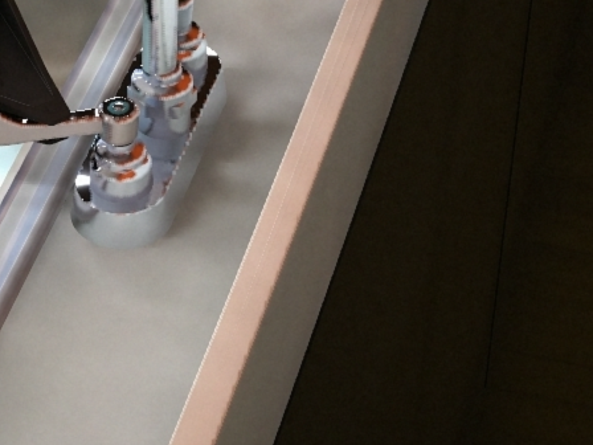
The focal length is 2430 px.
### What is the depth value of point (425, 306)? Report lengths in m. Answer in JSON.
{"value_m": 1.66}

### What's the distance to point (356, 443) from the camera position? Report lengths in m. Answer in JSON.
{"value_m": 1.41}

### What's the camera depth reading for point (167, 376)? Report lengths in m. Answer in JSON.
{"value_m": 1.13}

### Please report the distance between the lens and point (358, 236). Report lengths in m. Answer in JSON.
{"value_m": 1.25}

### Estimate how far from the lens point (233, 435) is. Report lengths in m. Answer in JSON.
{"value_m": 0.99}

